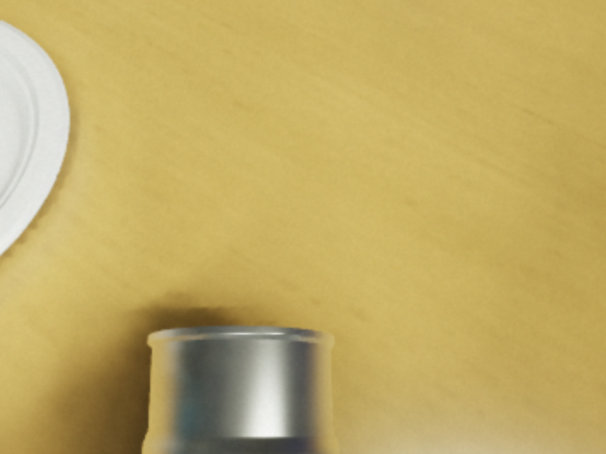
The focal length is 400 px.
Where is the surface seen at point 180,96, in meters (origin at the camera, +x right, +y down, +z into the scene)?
(-0.068, -0.069, 0.201)

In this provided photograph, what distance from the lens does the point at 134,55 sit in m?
0.206

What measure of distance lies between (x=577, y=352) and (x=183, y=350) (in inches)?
6.55

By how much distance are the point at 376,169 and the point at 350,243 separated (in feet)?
0.137

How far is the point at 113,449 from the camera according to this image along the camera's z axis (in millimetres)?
140

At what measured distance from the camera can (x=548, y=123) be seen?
235 millimetres

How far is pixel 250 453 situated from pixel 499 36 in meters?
0.261

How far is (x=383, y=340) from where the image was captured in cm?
17.5

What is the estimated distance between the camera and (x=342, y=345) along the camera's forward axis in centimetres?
17.0

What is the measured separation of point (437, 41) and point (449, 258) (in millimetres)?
132

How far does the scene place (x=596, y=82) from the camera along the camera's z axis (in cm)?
25.2

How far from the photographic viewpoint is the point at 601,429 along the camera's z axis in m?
0.179

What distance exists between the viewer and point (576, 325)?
7.62 inches

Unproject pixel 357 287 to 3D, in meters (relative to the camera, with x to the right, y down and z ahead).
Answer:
(0.020, 0.025, 0.181)

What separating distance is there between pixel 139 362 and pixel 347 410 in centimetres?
8.3

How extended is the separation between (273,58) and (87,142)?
0.361ft

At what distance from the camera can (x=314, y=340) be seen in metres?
0.111

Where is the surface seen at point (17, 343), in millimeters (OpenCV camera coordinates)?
(-116, 47, 144)
